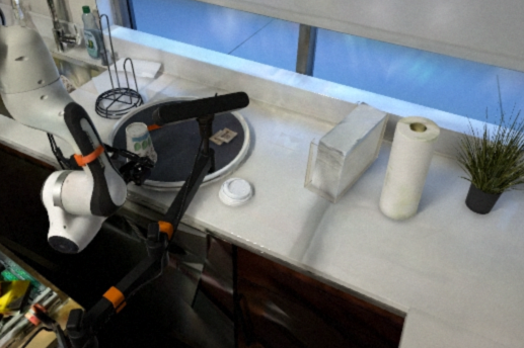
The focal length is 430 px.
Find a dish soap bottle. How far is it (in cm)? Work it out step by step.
Location: (90, 21)
Edge pixels: (89, 13), (96, 59)
Span in pixels = sqrt((96 - 89)**2 + (59 - 13)**2) = 47 px
Real span ~ 19.9 cm
Depth = focal length * real span / span in pixels = 430 * 19.9 / 47 = 182.1 cm
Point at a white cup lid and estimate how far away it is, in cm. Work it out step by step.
Location: (241, 192)
Edge pixels: (218, 192), (252, 192)
Span in pixels = 252 - 218 = 34 px
Real span ~ 9.5 cm
Depth = focal length * real span / span in pixels = 430 * 9.5 / 34 = 120.1 cm
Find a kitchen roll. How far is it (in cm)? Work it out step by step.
Location: (407, 145)
Edge pixels: (388, 162), (427, 173)
Span in pixels = sqrt((427 - 388)**2 + (173 - 162)**2) = 41 px
Real span ~ 10.0 cm
Depth = focal length * real span / span in pixels = 430 * 10.0 / 41 = 104.9 cm
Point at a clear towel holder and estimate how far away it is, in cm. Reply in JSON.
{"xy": [322, 179], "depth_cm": 119.2}
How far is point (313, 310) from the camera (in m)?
1.177
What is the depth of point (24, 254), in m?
2.045
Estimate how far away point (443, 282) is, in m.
1.017
